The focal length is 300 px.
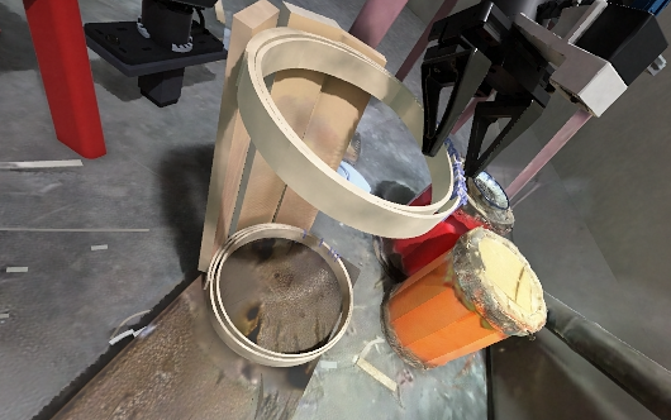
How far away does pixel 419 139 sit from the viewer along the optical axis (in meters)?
0.284

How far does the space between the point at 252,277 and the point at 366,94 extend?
0.839ft

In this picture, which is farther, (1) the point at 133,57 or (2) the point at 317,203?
(1) the point at 133,57

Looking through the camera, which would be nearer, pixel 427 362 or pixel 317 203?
pixel 317 203

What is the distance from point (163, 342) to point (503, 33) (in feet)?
1.294

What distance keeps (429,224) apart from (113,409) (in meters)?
0.299

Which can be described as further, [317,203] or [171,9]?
[171,9]

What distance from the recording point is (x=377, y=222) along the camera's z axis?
0.166 m

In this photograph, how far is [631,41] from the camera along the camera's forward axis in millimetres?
136

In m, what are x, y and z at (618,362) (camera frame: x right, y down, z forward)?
(0.402, 0.216, 0.335)

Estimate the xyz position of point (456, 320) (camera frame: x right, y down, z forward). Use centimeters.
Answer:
(18.8, 17.1, 41.2)

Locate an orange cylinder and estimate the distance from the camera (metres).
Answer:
[445,324], 0.428 metres

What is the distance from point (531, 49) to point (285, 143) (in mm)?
198

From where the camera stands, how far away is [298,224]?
442 mm

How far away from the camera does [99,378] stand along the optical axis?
0.277m

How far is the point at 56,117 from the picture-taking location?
1.612ft

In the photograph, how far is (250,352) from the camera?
31.1cm

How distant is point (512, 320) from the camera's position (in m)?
0.356
